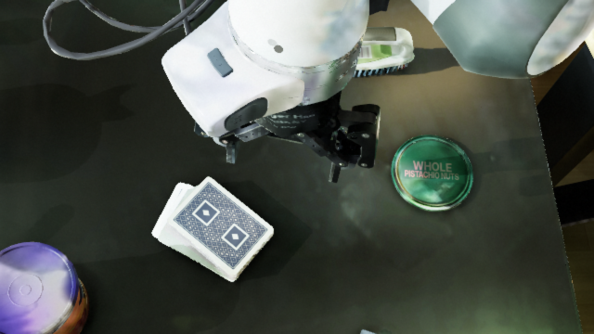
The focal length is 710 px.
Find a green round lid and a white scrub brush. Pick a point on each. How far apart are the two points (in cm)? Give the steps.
Green round lid: at (431, 166), depth ≈ 76.0 cm
White scrub brush: at (375, 44), depth ≈ 75.4 cm
Gap across the image ≈ 14.4 cm
Depth gap = 76.0 − 75.4 = 0.6 cm
Total distance = √(gap across the image² + depth gap²) = √(14.4² + 0.6²) = 14.4 cm
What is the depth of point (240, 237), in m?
0.697
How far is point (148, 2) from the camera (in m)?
0.825
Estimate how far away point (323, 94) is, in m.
0.463
